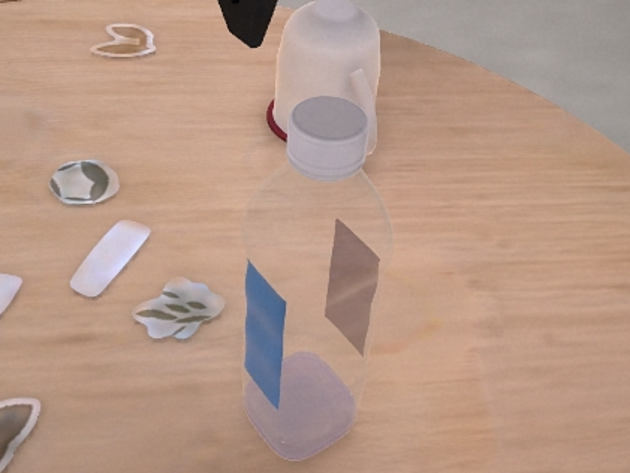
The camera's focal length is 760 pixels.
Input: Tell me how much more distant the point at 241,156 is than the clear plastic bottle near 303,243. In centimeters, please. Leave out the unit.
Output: 30.7
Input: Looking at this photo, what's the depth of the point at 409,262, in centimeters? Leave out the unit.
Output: 54.7
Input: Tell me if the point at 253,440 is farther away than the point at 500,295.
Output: no
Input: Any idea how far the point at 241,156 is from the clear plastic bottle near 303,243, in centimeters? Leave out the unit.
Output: 31.9
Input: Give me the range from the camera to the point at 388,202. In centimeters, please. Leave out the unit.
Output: 59.2
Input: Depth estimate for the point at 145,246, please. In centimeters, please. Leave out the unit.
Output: 54.0
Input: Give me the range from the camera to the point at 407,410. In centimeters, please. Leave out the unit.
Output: 45.9
